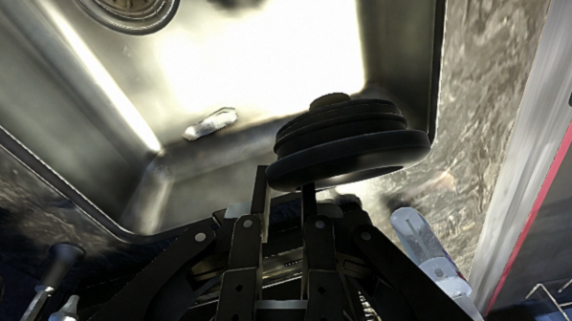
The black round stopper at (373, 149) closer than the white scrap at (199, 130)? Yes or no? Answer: yes
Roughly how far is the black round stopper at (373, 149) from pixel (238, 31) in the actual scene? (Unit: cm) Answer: The distance is about 28.6 centimetres.
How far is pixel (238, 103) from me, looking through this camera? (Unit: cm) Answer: The camera is 38.3 centimetres from pixel (238, 103).
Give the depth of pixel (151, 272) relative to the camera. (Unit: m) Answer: I'd estimate 0.096 metres.
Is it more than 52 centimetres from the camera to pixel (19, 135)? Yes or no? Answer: no
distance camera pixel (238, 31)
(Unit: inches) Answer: It's roughly 12.8 inches from the lens.
